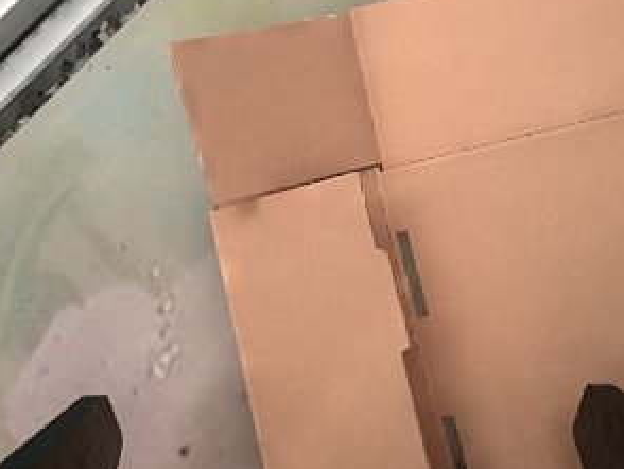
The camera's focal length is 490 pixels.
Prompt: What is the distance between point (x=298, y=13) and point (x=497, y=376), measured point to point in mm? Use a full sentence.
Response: The direct distance between point (x=298, y=13) and point (x=497, y=376) works out to 107 millimetres.

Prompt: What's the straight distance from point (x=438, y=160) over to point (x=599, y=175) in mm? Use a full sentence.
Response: The distance separating point (x=438, y=160) and point (x=599, y=175) is roughly 40 millimetres.

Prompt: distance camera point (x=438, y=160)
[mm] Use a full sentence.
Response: The distance from the camera to point (x=438, y=160) is 122 millimetres.

